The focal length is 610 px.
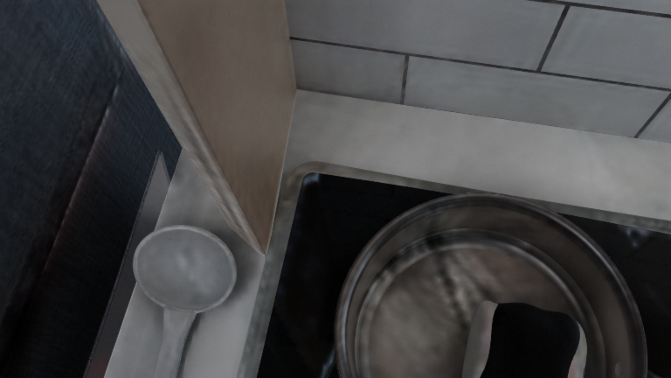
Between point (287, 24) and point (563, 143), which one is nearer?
point (287, 24)

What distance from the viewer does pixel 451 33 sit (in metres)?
0.219

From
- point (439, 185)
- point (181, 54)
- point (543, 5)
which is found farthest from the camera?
point (439, 185)

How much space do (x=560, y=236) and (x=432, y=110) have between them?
0.270 feet

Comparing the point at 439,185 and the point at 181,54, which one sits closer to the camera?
the point at 181,54

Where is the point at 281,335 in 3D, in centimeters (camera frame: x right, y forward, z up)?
(-2.0, 22.5, -5.4)

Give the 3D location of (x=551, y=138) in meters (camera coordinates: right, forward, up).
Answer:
(0.091, 0.258, 0.021)

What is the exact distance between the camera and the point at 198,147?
0.543 ft

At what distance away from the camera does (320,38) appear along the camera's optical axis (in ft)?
0.776

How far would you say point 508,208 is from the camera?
0.213 metres

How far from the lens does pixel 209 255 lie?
23.5cm

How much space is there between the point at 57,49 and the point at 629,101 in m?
0.259

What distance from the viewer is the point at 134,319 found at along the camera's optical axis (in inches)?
9.21

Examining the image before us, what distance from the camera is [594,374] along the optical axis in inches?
8.38

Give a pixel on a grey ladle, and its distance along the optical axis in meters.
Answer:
(201, 265), 0.237 meters

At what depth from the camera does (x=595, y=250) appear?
204 millimetres

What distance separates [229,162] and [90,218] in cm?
21.5

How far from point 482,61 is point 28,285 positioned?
9.51 inches
